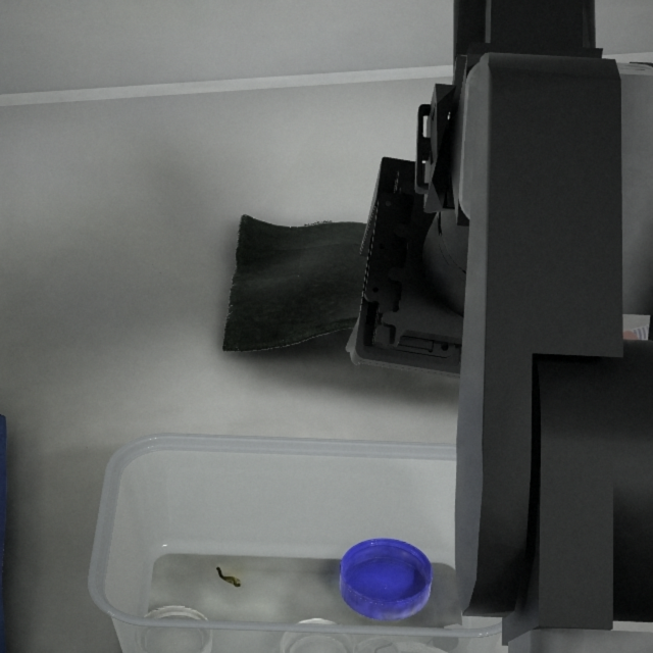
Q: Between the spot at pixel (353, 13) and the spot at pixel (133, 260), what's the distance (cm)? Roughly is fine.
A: 26 centimetres
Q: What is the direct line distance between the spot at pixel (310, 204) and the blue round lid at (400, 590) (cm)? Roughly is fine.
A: 33 centimetres
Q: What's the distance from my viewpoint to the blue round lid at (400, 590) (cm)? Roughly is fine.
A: 76 centimetres
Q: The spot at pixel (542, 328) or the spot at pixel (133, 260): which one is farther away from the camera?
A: The spot at pixel (133, 260)
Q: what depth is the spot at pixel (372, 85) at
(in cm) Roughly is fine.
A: 115 centimetres
